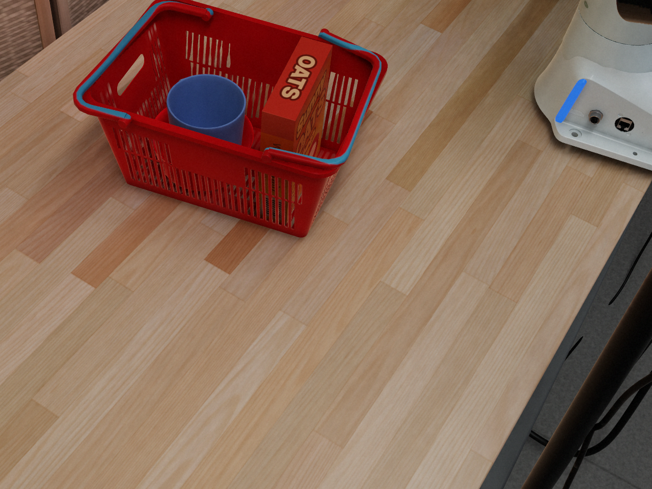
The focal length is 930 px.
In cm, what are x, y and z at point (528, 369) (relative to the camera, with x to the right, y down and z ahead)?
(21.7, 13.3, 99.1)

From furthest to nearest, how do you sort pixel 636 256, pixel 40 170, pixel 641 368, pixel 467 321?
pixel 636 256 > pixel 641 368 > pixel 40 170 > pixel 467 321

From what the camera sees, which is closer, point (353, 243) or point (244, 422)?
point (244, 422)

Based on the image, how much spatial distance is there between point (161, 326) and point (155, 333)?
11mm

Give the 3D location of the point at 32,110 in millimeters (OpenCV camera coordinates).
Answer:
(-367, -168, 1157)

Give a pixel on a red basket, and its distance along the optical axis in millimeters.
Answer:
(155,29), 1084 millimeters

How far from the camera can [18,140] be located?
1124 mm

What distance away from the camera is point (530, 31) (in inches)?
52.81

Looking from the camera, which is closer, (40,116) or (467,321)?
(467,321)

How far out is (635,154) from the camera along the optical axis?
117.1 cm

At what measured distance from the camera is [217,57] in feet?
3.671

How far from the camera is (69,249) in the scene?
1032mm

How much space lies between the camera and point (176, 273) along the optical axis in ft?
3.364

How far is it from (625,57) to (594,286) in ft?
0.905

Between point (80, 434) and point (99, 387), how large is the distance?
53 millimetres

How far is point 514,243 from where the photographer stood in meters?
1.095

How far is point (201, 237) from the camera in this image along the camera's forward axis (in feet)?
3.473

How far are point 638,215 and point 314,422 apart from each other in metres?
1.495
